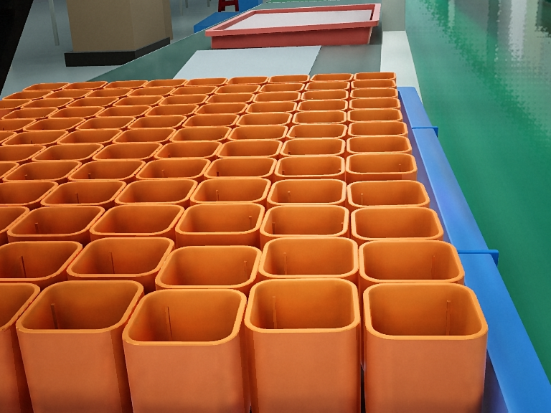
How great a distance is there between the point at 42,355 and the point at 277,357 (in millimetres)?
65

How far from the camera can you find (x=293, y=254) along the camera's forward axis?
24.7 cm

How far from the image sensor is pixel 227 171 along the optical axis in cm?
34.5

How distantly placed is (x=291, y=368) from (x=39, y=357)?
7.0 cm

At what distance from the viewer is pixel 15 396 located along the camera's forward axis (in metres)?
0.202

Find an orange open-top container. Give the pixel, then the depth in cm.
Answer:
(374, 142), 36.8 cm

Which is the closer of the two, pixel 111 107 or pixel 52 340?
pixel 52 340

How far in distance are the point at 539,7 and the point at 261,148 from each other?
1.440 meters

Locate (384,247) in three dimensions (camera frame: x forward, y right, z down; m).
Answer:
(0.239, 0.037, 0.014)

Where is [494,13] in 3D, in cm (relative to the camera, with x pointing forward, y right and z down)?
(152.4, 47.6, -42.0)

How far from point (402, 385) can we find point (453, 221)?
12.5 centimetres

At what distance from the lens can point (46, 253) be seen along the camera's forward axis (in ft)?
0.830

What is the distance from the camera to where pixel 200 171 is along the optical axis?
34.6cm

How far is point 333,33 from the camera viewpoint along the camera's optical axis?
1069 millimetres

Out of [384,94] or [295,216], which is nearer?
[295,216]

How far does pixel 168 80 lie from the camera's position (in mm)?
566

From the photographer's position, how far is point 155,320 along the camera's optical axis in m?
0.213

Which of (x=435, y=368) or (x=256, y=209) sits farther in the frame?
(x=256, y=209)
